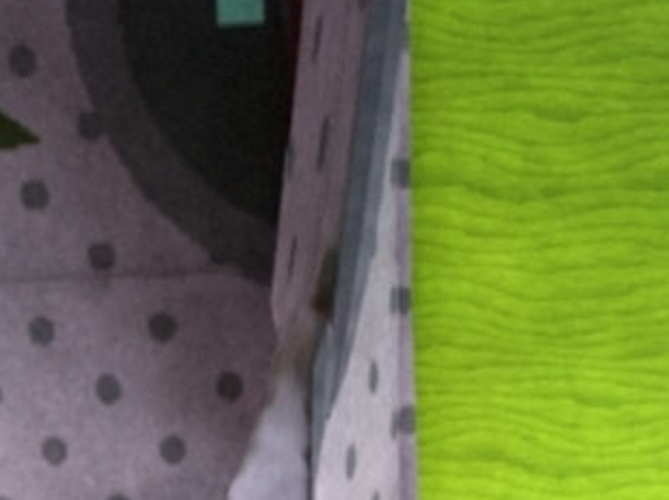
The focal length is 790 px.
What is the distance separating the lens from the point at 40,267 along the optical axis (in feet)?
0.722

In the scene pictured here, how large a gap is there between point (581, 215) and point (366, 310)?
0.234ft

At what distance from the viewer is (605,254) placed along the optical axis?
9.23 inches

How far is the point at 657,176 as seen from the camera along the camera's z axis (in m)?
0.233

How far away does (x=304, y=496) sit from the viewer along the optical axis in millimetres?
88

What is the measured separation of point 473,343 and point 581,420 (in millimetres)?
39

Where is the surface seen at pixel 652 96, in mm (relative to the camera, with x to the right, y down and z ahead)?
(84, -40, 232)

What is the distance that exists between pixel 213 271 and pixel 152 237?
0.064 feet

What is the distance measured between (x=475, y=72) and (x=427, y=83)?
0.042ft

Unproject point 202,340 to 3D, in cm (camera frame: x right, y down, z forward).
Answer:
(-3.7, 2.6, 21.9)

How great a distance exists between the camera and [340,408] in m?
0.186

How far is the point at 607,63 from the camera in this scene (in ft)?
0.758

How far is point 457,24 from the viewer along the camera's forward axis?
22.9 centimetres

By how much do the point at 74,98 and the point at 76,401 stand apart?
0.085m

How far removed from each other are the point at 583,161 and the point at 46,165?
0.148 metres

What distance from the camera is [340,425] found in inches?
7.31

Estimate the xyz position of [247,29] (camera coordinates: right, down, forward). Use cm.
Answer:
(-2.4, -5.8, 21.9)

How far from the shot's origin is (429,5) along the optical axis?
229 millimetres
